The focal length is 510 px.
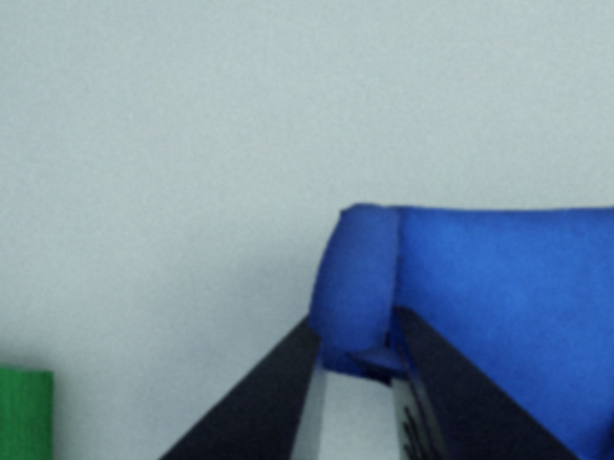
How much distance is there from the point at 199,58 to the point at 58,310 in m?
0.112

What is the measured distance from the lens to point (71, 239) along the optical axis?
0.181m

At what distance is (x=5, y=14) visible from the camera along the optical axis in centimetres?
21.2

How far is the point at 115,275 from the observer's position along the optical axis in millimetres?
177

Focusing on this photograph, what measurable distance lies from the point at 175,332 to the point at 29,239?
72 millimetres

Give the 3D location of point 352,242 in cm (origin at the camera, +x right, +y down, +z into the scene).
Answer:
(0.8, 0.2, 8.6)

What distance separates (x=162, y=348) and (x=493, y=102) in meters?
0.152

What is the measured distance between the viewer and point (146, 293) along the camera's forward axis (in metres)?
0.175

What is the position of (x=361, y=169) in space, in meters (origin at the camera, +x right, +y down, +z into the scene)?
(0.019, -0.022, 0.180)

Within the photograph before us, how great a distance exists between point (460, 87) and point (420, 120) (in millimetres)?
22

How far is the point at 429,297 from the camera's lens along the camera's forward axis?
0.097 metres

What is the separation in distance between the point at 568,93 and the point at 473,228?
123 mm

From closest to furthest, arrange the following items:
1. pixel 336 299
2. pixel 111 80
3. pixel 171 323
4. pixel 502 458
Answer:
pixel 502 458 → pixel 336 299 → pixel 171 323 → pixel 111 80

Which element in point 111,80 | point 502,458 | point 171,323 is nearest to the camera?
point 502,458

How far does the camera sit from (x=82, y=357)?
17.1 centimetres

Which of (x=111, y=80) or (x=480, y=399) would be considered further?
(x=111, y=80)

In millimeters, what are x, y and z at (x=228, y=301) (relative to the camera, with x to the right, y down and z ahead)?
(-27, 24, 172)

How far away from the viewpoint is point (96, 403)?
0.167 meters

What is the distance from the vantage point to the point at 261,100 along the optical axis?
18.9cm

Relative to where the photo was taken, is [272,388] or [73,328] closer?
[272,388]

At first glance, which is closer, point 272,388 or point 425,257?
point 272,388

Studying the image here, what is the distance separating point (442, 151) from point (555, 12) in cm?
9.0

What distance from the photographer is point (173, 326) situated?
17.2 cm
